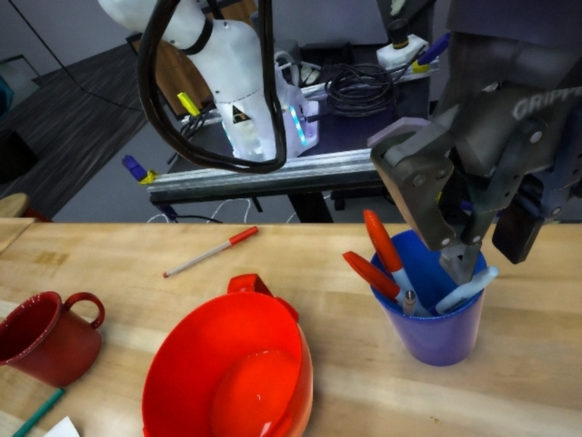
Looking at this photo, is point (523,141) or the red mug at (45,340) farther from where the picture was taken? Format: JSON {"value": "red mug at (45,340)"}
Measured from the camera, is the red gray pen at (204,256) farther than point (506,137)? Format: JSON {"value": true}
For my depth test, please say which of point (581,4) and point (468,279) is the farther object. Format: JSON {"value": "point (468,279)"}
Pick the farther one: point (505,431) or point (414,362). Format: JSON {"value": "point (414,362)"}
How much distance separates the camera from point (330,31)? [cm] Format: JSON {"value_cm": 95.9}
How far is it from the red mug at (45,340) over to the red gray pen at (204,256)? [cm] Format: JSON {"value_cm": 19.9}
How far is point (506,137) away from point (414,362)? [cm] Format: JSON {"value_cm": 23.3}
